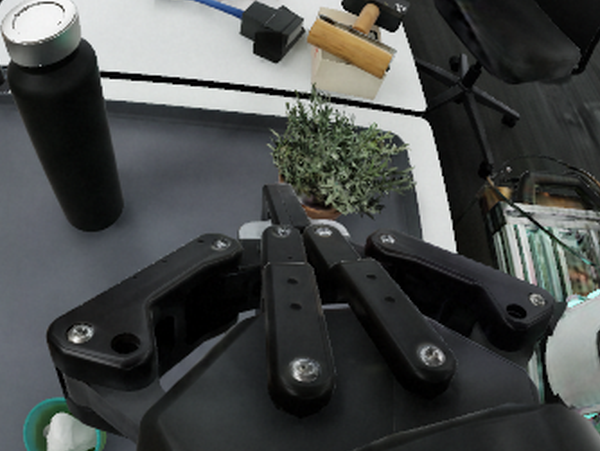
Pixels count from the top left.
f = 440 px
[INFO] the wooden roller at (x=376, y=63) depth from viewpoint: 22.3 inches
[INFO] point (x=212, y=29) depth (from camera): 25.8 inches
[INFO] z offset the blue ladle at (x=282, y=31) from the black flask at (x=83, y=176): 10.3 inches
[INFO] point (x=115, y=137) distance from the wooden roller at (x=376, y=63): 14.1 inches
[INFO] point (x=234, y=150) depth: 21.4 inches
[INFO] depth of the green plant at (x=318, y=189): 16.4 inches
